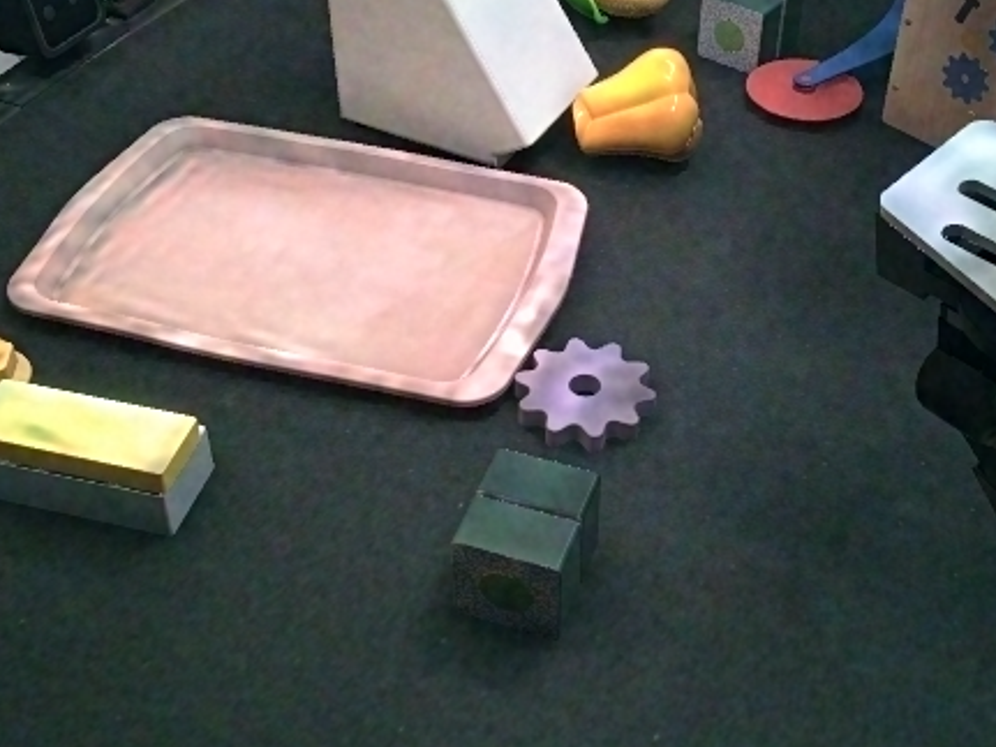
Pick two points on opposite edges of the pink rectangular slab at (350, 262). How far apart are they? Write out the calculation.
Actual size ~ 22.8 cm
Edges: (65, 205), (560, 304)
Size in pixels = sqrt((560 - 65)**2 + (304 - 205)**2) = 505 px
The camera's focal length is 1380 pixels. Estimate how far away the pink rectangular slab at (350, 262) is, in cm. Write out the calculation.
Depth = focal length * actual size / size in pixels = 1380 * 22.8 / 505 = 62.3 cm
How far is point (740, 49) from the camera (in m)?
0.722
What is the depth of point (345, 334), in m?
0.562
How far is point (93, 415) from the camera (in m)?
0.480
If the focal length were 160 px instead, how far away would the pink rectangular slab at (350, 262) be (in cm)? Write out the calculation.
Depth = focal length * actual size / size in pixels = 160 * 22.8 / 505 = 7.2 cm
